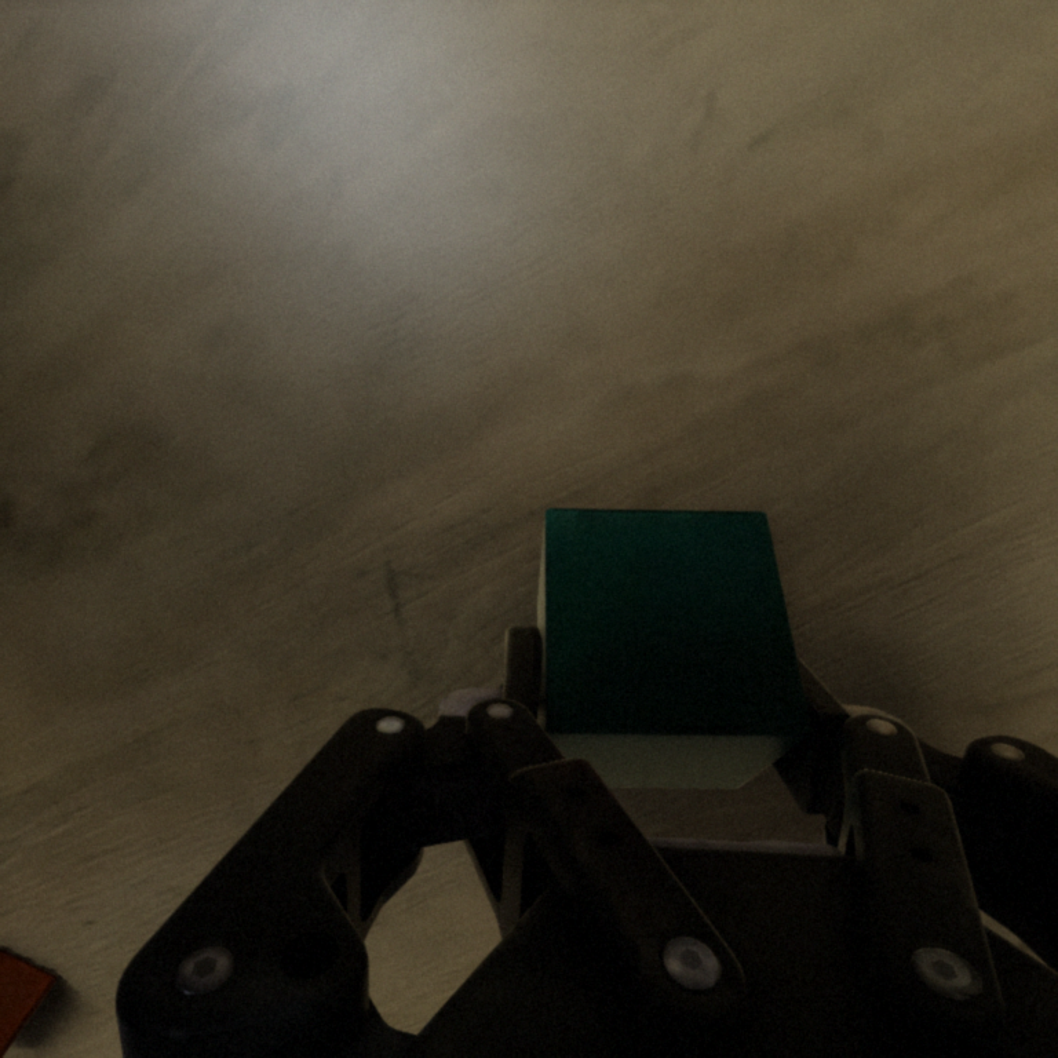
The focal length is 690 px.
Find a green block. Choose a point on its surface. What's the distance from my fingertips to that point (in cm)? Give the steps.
Where the fingertips would meet: pixel (641, 664), depth ≈ 17.1 cm
Green block: pixel (703, 650), depth ≈ 13.7 cm
Forward = object depth − fingertip depth = 13.7 − 17.1 = -3.4 cm
Right of the fingertips ≈ 0.7 cm
Down from the fingertips ≈ -0.9 cm
Distance = √(forward² + right² + down²) = √((-3.4)² + 0.7² + (-0.9)²) = 3.6 cm
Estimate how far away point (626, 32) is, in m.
0.172
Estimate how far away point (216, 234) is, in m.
0.186
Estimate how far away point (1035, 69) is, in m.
0.174
